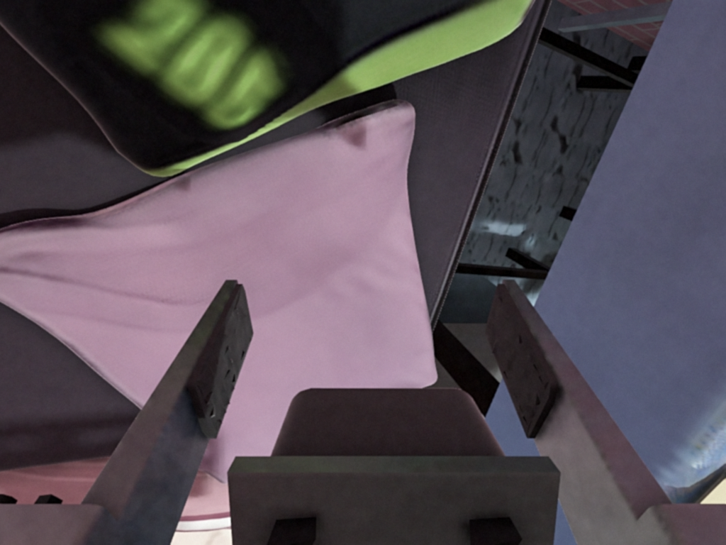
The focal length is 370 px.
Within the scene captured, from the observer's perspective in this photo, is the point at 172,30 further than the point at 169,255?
No

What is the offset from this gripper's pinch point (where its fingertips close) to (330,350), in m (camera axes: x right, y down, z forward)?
(-0.025, 0.040, 0.120)

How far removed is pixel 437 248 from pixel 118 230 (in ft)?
0.635

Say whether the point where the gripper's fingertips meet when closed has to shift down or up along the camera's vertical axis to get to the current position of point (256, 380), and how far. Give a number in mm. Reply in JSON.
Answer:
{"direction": "down", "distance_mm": 58}

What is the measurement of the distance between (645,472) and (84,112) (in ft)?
0.734

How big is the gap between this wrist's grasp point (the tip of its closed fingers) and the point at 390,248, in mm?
104

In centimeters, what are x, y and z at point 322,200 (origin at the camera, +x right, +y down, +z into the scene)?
(-2.3, -4.1, 21.1)

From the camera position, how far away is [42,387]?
210mm

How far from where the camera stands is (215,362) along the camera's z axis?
0.102 m

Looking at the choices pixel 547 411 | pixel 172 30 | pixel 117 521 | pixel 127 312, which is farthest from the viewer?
pixel 127 312

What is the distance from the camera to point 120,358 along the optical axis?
0.203 metres

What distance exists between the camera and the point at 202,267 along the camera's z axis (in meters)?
0.196

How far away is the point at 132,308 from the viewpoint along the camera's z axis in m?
0.194

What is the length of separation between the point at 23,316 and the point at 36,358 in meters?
0.027

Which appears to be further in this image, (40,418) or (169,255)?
(40,418)

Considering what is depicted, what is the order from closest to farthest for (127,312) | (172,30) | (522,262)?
(172,30) < (127,312) < (522,262)

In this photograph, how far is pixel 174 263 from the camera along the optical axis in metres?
0.192

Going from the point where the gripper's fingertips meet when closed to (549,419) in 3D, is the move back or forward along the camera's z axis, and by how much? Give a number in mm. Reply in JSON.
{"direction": "back", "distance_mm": 38}

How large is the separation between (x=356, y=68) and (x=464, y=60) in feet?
0.280

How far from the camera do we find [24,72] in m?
0.146

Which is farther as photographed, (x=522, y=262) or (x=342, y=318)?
(x=522, y=262)

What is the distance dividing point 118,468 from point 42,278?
146 mm

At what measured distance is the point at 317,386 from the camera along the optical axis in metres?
0.270

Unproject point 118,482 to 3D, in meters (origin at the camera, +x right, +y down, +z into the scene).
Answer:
(-0.047, 0.040, 0.070)

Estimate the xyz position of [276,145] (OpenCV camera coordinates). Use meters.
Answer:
(-0.045, -0.066, 0.191)

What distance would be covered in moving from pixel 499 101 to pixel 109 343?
0.881ft

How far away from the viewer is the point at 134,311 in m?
0.195
